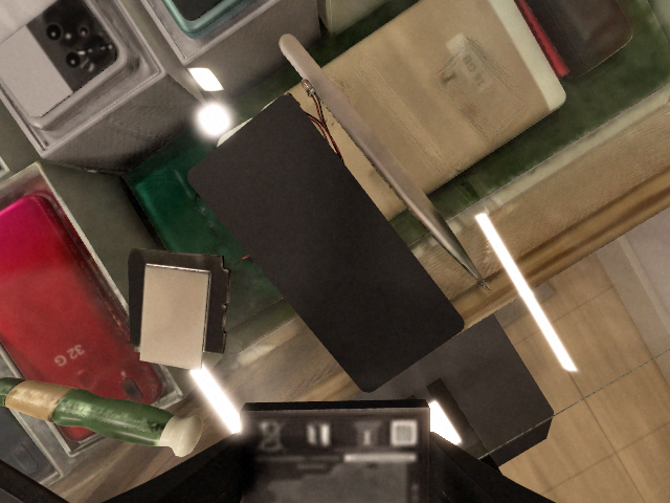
[request] Taking 5 centimetres as the threshold, is the green screwdriver seen at x=12, y=392 beyond it from the camera?
[reply] Yes.
[request] Taking 50 centimetres as the threshold, is the spot at x=625, y=481 beyond it from the camera?
[reply] Yes.
[request] Taking 9 centimetres as the threshold, is the small grey plate seen at x=164, y=302 beyond it from the camera?
[reply] Yes.
[request] Taking 60 centimetres as the threshold, is the spot at x=580, y=474 beyond it from the camera?
[reply] Yes.
[request] Taking 20 centimetres as the threshold, is the spot at x=25, y=400 beyond it from the camera?
[reply] No.
[request] Taking 4 centimetres as the threshold, is the spot at x=299, y=494 beyond it from the camera?
[reply] Yes.
